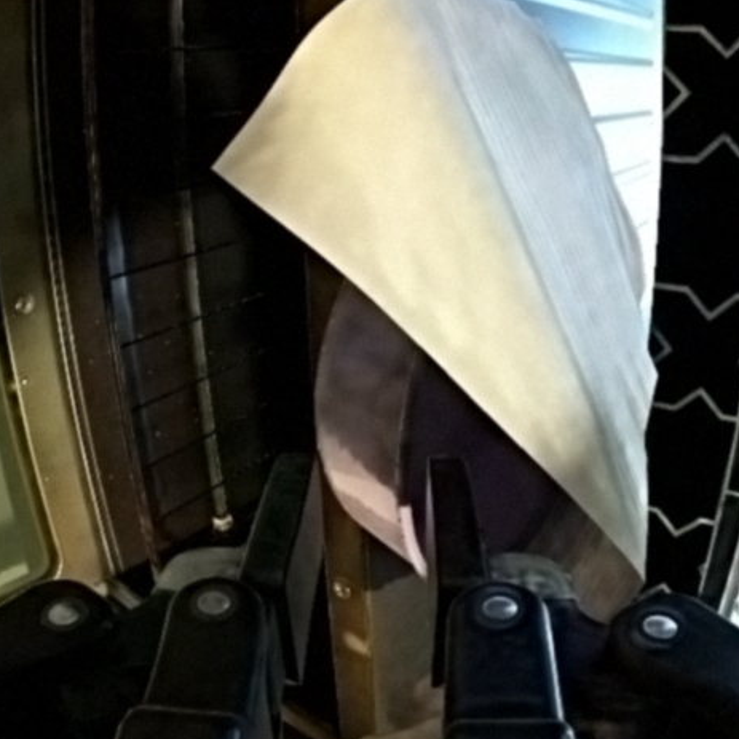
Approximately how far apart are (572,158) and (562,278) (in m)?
0.06

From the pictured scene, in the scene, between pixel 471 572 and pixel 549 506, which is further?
pixel 549 506

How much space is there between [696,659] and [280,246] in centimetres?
37.3

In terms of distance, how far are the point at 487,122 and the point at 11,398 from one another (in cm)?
26.5

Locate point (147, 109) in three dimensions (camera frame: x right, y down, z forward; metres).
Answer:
(-0.111, -0.124, 0.319)

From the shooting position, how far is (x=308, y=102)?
0.11m

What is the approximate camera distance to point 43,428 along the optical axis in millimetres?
317

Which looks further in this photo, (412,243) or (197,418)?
(197,418)

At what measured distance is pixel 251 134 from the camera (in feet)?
0.39

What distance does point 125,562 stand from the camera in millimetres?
370

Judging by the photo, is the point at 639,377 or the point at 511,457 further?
the point at 511,457

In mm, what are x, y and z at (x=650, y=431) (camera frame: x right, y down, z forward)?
(250, 63, 604)

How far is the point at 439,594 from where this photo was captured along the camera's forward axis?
91 mm

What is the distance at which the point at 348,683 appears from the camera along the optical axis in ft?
0.82

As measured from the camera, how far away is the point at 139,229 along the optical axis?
335 millimetres

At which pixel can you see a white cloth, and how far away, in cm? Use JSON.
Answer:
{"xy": [364, 150], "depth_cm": 10.7}

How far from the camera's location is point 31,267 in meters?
0.29

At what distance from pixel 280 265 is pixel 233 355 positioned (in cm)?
6.1
